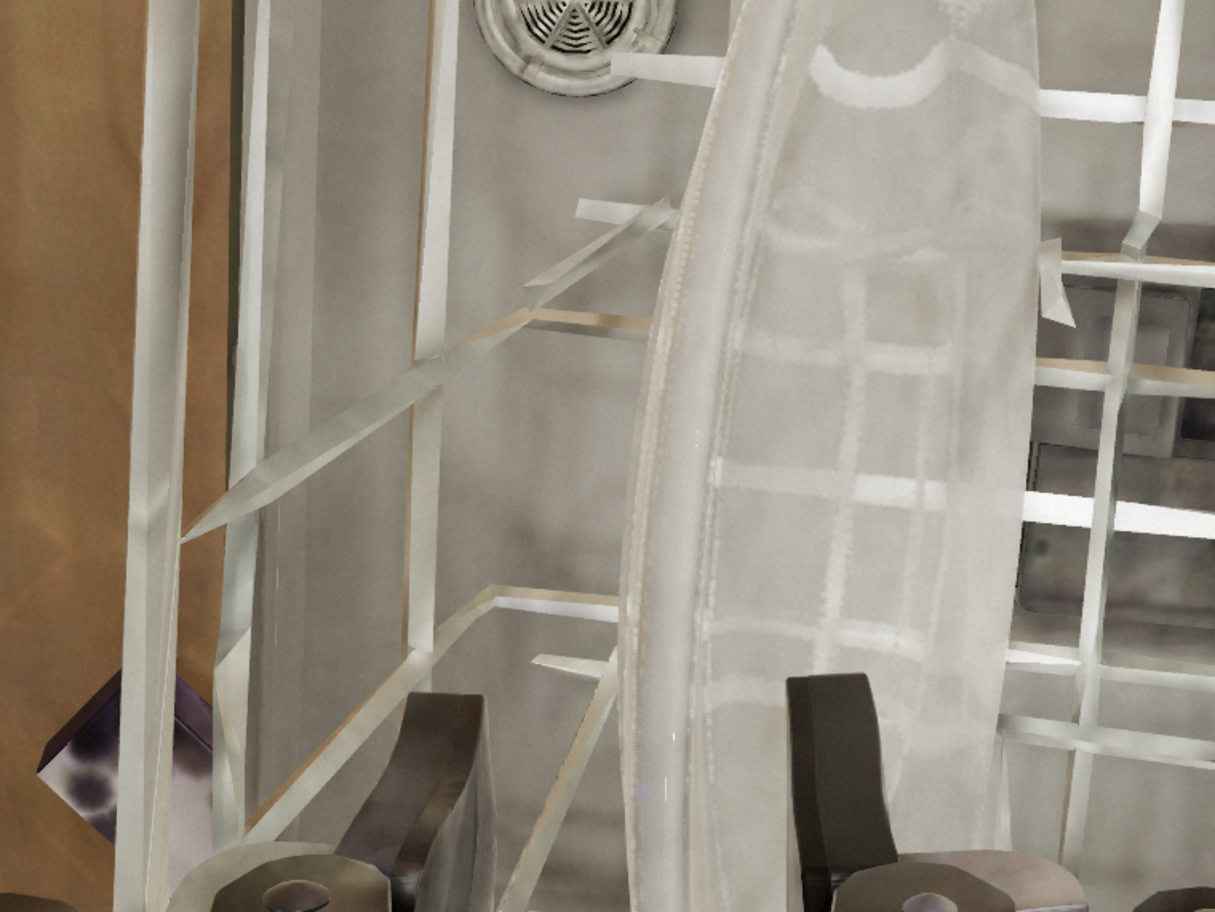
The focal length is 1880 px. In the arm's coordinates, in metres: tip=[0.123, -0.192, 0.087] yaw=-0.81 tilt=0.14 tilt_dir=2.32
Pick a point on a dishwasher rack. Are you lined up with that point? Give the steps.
Dishwasher rack: at (152, 357)
Spot straight below the gripper: (719, 583)
Error right in the image ≈ -0.063 m
Error up in the image ≈ 0.028 m
Image right, in the arm's axes = (cos(yaw), sin(yaw)) = (cos(-0.81), sin(-0.81)) = (0.689, -0.724)
Image up, in the arm's axes = (-sin(yaw), cos(yaw)) = (0.724, 0.689)
Move = error right × image right + error up × image up = -0.063 × (0.689, -0.724) + 0.028 × (0.724, 0.689) = (-0.023, 0.065) m
New position = tip + move = (0.123, -0.192) + (-0.023, 0.065) = (0.100, -0.127) m
Distance to move = √((-0.023)² + 0.065²) = 0.069 m
Lined up (within 0.02 m)? 0.069 ≥ 0.02, so no
